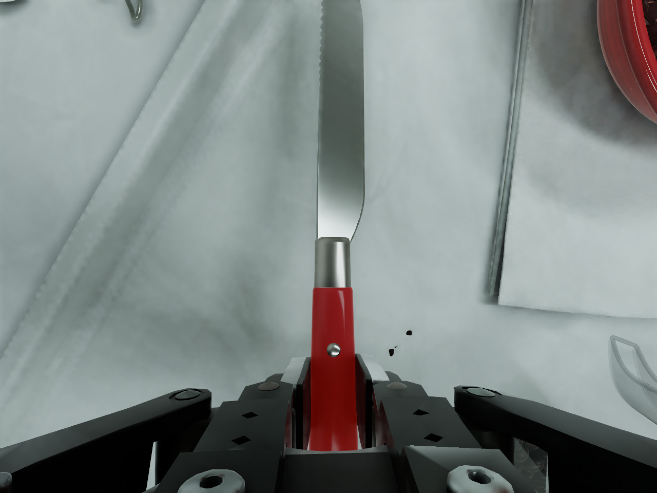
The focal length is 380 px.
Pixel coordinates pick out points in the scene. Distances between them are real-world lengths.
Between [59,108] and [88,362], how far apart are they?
0.132m

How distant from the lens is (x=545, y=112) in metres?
0.180

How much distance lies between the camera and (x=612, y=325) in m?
0.205

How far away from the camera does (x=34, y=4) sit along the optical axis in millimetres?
180

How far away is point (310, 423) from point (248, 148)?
126 mm

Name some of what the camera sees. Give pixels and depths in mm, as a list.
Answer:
- clear container (633,384): 158 mm
- red-handled knife (330,281): 131 mm

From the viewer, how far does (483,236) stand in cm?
19.6

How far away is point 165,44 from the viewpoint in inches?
7.21

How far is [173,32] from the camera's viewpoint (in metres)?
0.182

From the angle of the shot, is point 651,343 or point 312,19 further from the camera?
point 651,343

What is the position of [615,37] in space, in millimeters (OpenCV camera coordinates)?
(108, -79, 145)

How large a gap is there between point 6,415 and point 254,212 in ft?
0.540

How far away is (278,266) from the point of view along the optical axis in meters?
0.199

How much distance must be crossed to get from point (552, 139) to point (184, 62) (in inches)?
6.65

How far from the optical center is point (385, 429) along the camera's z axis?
0.212 feet

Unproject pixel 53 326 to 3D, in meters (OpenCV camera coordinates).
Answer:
(-0.132, 0.039, 0.185)

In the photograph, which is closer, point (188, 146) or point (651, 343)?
point (188, 146)
